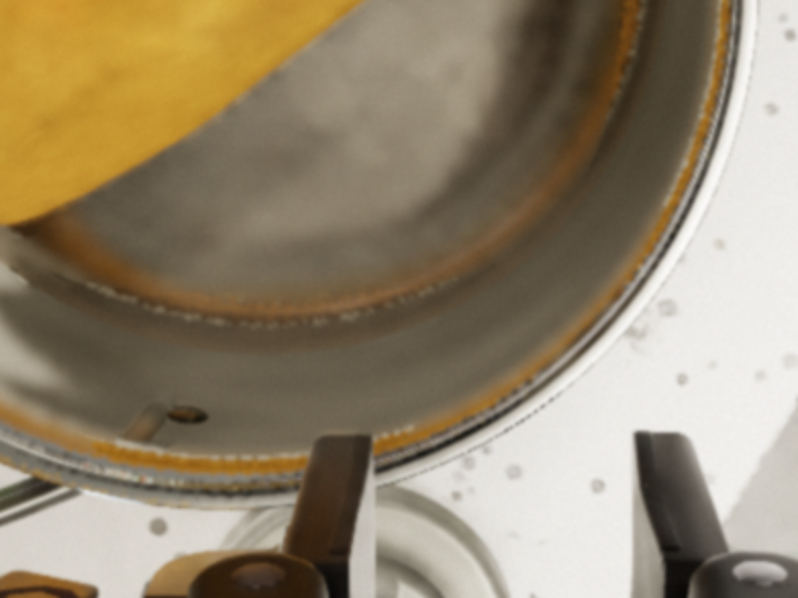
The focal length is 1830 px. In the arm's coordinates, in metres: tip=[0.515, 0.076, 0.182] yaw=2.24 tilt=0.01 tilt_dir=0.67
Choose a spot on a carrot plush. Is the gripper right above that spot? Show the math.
Carrot plush: at (33, 90)
Spot straight below the gripper: (492, 287)
Offset right in the image ≈ -0.059 m
Offset up in the image ≈ 0.043 m
Image right, in the arm's axes = (cos(yaw), sin(yaw)) = (cos(2.24), sin(2.24)) = (-0.620, 0.784)
Image up, in the arm's axes = (-sin(yaw), cos(yaw)) = (-0.784, -0.620)
Move = offset right * image right + offset up * image up = -0.059 * (-0.620, 0.784) + 0.043 * (-0.784, -0.620) = (0.003, -0.073) m
Target = tip + move = (0.515, 0.076) + (0.003, -0.073) = (0.518, 0.003) m
Length of the move = sqrt(0.003^2 + (-0.073)^2) = 0.073 m
Lined up (within 0.02 m)? 0.073 >= 0.02, so no
